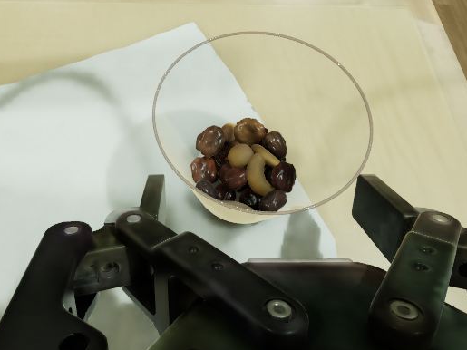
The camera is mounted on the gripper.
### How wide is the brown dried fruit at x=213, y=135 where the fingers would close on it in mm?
18 mm

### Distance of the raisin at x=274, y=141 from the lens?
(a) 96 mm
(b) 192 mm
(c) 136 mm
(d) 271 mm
b

